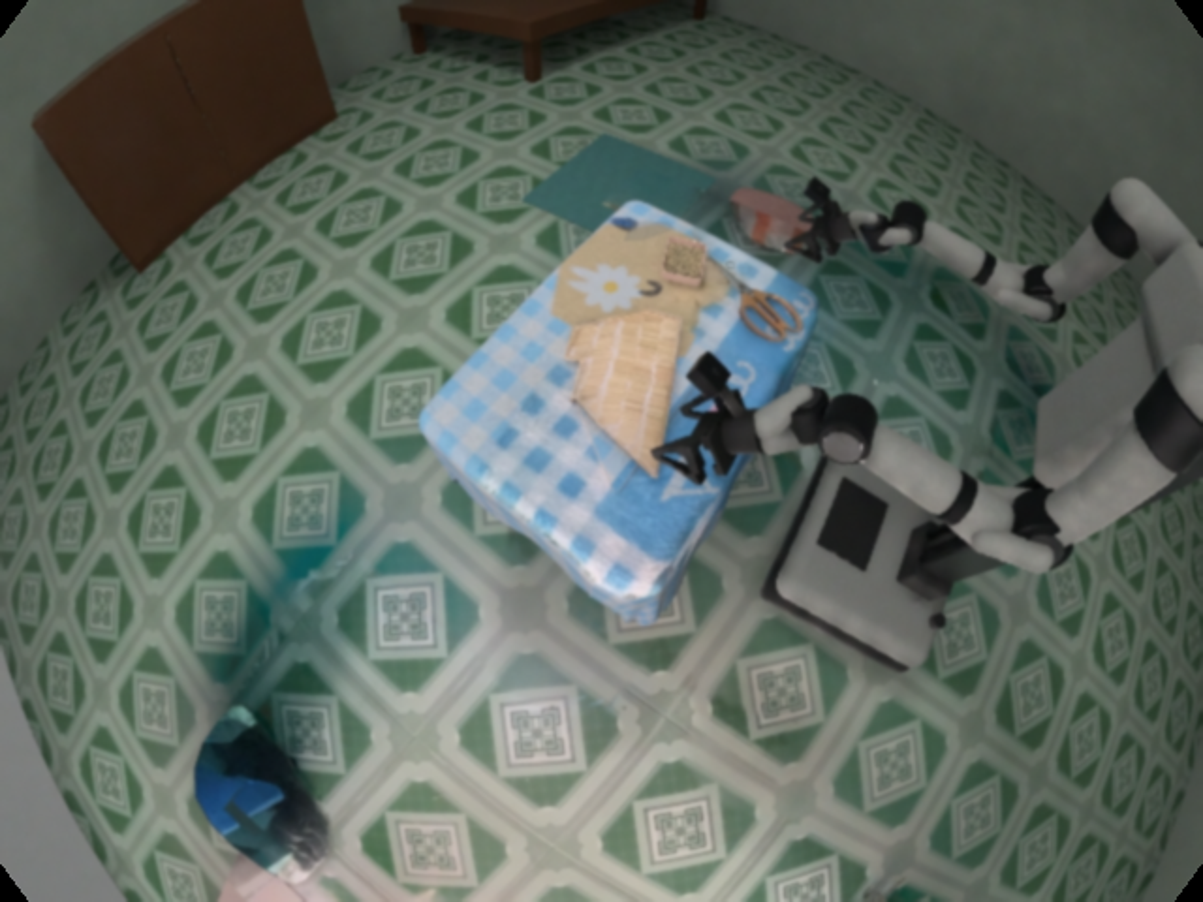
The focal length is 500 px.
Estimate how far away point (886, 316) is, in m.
1.665
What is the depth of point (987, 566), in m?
0.835
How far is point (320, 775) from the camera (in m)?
0.997
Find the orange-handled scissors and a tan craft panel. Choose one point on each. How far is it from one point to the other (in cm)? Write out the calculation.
Orange-handled scissors: pixel (760, 303), depth ~ 90.9 cm
Tan craft panel: pixel (626, 389), depth ~ 81.8 cm
Gap across the image ~ 32.3 cm
Depth gap = 90.9 - 81.8 = 9.1 cm
Total distance = sqrt(gap across the image**2 + depth gap**2) = sqrt(32.3**2 + 9.1**2) = 33.6 cm
